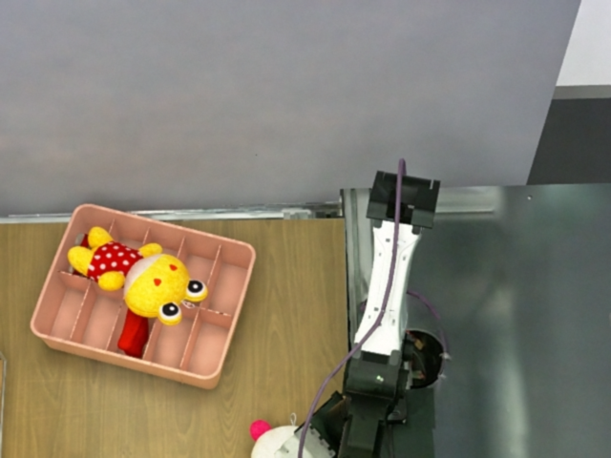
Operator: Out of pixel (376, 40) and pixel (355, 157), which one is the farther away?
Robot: pixel (355, 157)
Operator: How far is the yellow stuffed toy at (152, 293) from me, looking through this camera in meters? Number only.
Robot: 2.17
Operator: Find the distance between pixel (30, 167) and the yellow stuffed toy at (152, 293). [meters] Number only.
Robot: 0.32
